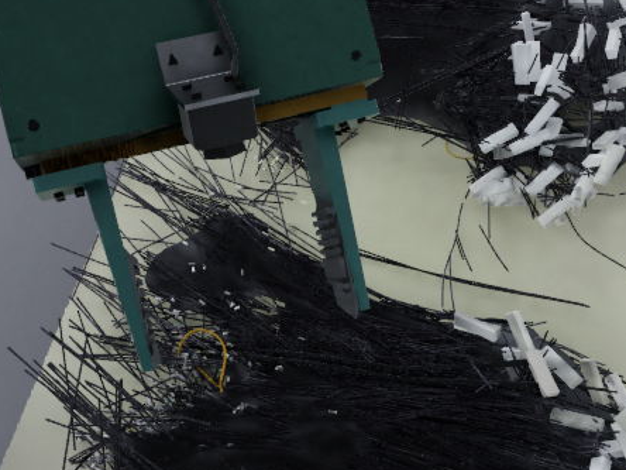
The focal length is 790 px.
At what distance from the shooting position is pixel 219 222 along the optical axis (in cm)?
66.5

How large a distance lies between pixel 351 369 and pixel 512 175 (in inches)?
10.36

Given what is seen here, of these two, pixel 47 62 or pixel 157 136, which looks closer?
pixel 47 62

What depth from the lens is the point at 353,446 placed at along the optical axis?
53.9 cm

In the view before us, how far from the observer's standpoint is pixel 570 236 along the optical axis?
70.0 cm

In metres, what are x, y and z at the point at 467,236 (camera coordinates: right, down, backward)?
(0.130, 0.000, -0.689)

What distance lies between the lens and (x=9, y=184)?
5.164ft

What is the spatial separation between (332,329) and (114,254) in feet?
1.115

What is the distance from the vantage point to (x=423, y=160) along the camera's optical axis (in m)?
0.733

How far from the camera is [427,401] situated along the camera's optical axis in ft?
1.871

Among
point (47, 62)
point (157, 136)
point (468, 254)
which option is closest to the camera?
point (47, 62)

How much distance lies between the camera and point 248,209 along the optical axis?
2.241ft

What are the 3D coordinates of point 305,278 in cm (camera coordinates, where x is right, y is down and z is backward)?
(-0.7, 3.5, -64.0)

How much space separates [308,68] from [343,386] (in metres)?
0.316

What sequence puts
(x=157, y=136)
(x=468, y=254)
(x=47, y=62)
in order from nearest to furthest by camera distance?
(x=47, y=62) → (x=157, y=136) → (x=468, y=254)

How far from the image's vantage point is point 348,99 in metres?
0.321

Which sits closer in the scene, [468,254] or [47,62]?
[47,62]

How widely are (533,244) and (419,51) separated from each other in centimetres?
19.7

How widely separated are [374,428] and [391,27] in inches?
14.24

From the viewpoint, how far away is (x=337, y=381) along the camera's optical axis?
57.9cm

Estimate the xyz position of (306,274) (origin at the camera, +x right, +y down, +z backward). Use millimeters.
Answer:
(-6, 31, -641)

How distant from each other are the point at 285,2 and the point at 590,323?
443mm
